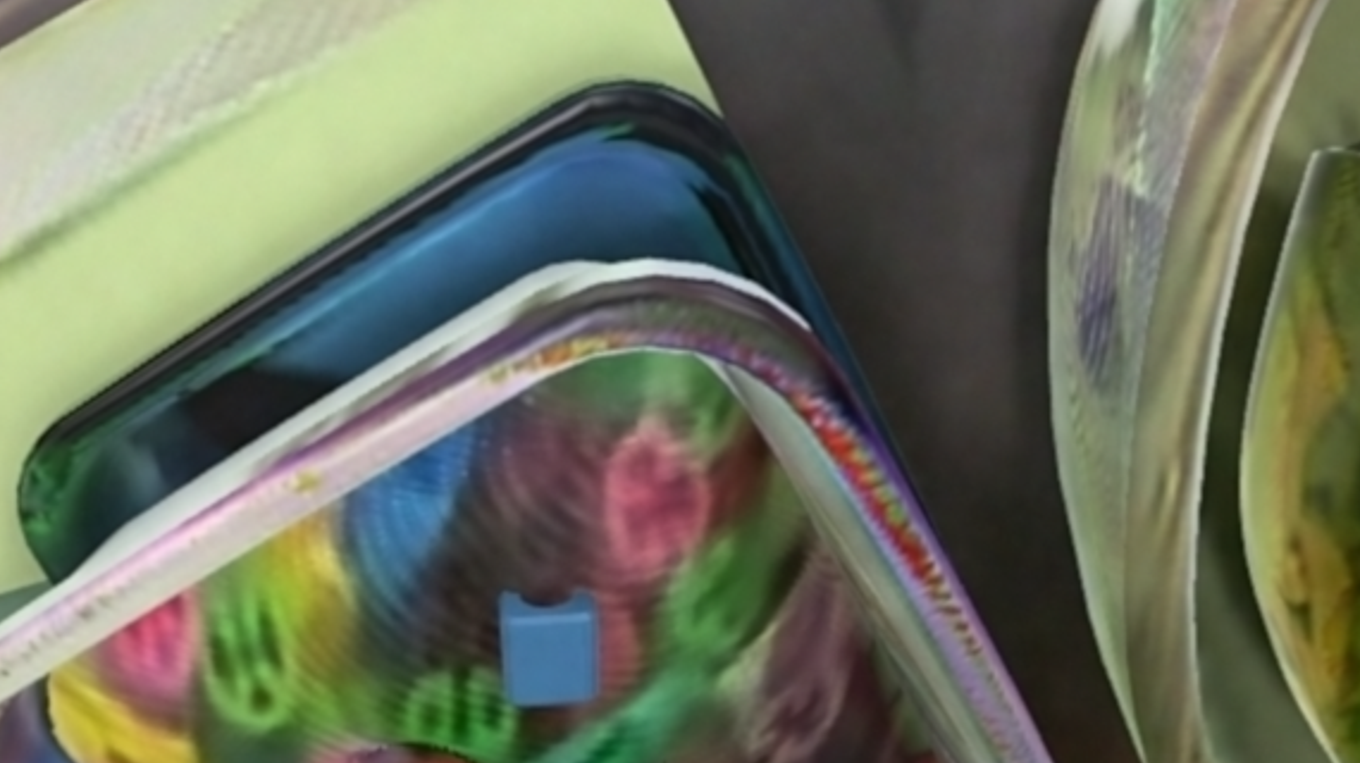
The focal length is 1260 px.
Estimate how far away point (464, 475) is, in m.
0.142
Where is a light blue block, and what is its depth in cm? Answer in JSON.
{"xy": [533, 671], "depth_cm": 13.9}
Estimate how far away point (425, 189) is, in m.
0.167
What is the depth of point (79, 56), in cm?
16.7
